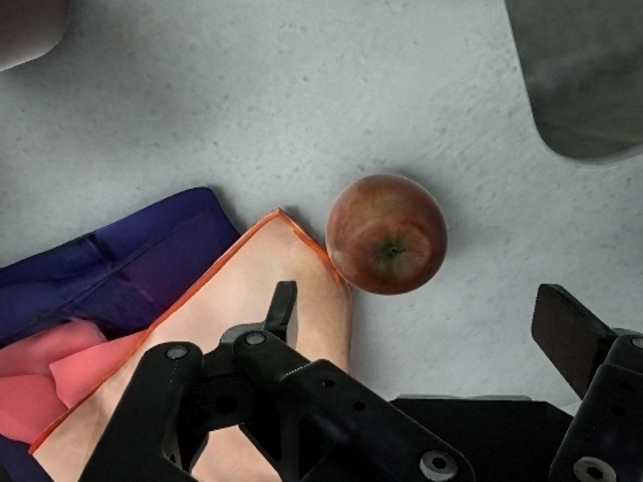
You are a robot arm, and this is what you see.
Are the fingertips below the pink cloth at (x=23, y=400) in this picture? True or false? False
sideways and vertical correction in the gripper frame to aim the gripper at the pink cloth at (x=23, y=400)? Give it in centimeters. left by 22.9 and down by 11.7
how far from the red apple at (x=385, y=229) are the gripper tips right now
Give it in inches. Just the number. 1.8
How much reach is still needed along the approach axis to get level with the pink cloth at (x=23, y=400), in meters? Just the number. 0.077
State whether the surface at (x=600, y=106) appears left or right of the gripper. right
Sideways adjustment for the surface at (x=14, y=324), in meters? left by 0.232
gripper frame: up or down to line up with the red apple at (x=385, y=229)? up
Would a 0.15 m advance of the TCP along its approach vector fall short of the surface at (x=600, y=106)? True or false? True
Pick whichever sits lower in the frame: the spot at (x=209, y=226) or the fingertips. The fingertips
